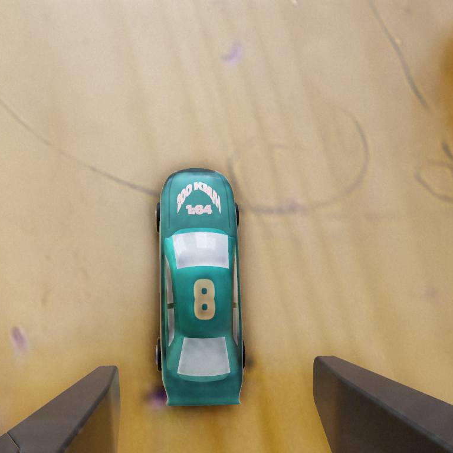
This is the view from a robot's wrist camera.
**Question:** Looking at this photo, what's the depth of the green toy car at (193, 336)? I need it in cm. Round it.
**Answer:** 13 cm

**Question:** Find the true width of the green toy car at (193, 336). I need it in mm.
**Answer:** 23 mm

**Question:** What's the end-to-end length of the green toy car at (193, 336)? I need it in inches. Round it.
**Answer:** 3 in

